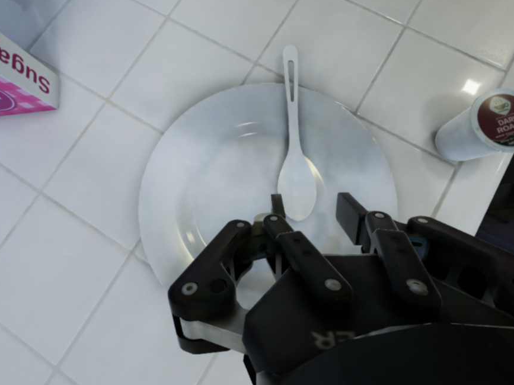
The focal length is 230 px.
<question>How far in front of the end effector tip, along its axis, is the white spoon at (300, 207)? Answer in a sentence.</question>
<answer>The approach-axis offset between the TCP and the white spoon is 22mm.</answer>
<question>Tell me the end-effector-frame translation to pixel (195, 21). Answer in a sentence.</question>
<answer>In the tool frame, the offset from the fingertips to pixel (195, 21) is 106mm to the left, 152mm up and 134mm forward.</answer>
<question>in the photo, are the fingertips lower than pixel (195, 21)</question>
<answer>Yes.</answer>
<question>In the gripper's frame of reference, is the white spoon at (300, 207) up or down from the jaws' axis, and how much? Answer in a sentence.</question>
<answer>In the gripper's own frame, the vertical correction needed to align with the white spoon at (300, 207) is 13mm down.</answer>
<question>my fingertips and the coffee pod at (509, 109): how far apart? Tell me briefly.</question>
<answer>Straight-line range from the fingertips to the coffee pod: 163mm.</answer>
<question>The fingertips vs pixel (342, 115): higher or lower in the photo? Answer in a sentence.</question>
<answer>In the photo, the fingertips appear lower than pixel (342, 115).</answer>
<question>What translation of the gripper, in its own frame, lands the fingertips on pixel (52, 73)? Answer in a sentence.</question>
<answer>The fingertips will meet pixel (52, 73) after a gripper-frame move of 246mm to the left, 99mm up and 93mm forward.</answer>
